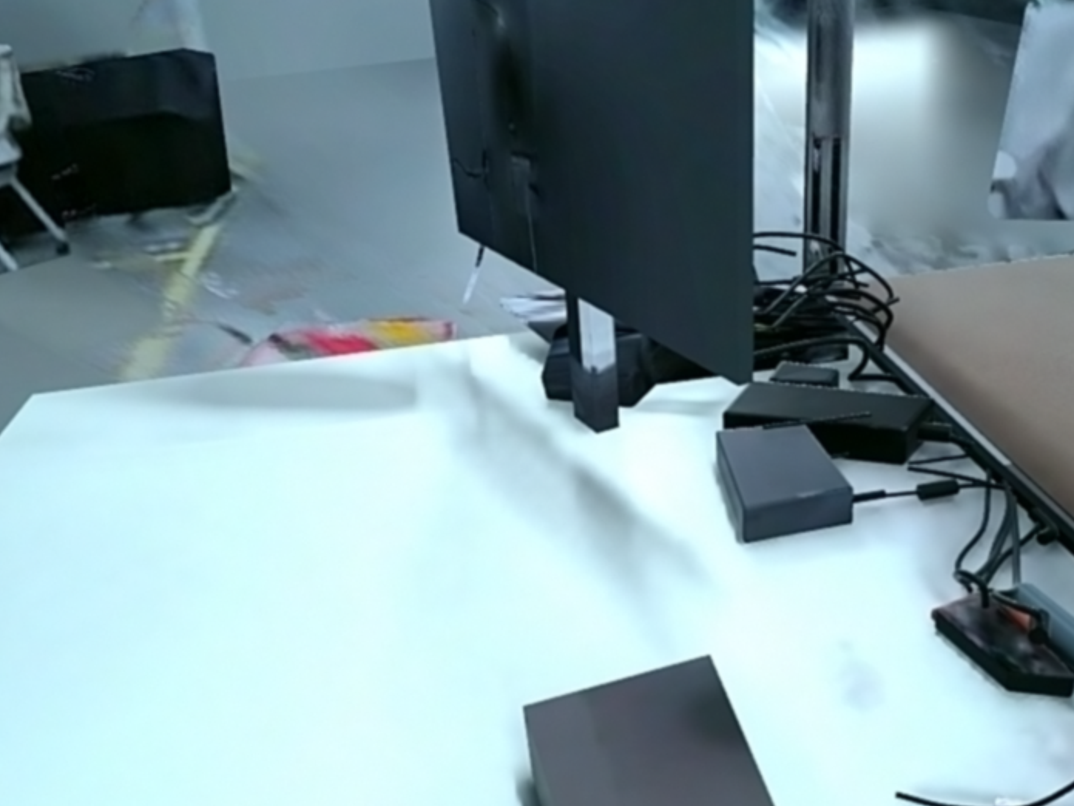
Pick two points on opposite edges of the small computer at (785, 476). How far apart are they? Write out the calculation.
Physical span ≈ 9.2 cm
Opposite edges: (725, 488), (837, 467)
Span in pixels = √((837 - 725)² + (488 - 467)²) = 114 px
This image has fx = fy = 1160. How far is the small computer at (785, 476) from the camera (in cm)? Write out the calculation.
Depth = focal length · physical span / span in pixels = 1160 · 9.2 / 114 = 93.6 cm
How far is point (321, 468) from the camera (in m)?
1.103
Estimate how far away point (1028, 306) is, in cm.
128.1
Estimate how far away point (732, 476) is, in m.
0.938
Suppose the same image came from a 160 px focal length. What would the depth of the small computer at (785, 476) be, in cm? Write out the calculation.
Depth = focal length · physical span / span in pixels = 160 · 9.2 / 114 = 12.9 cm
